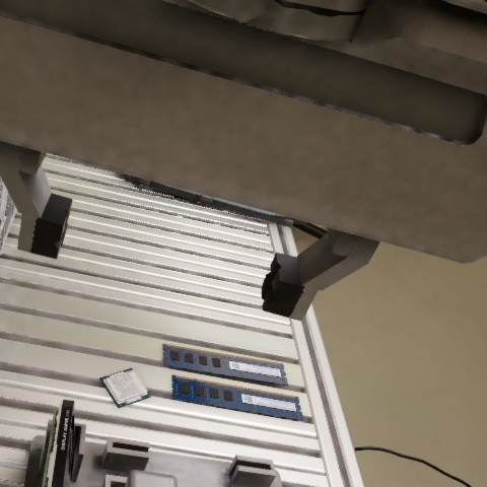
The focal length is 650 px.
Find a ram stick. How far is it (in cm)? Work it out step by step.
Pixel: (258, 403)
Opposite edges: (172, 386), (301, 409)
Size in pixels = sqrt((301 - 172)^2 + (409 - 386)^2) = 131 px
Physical size: about 13.3 cm
Distance from the camera = focal length * physical size / size in pixels = 650 * 13.3 / 131 = 66.0 cm
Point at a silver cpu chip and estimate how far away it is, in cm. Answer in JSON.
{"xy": [125, 386], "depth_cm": 61.3}
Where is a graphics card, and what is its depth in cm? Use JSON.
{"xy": [63, 451], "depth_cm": 44.8}
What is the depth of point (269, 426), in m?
0.63
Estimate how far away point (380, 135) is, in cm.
18.7
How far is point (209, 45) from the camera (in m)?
0.18
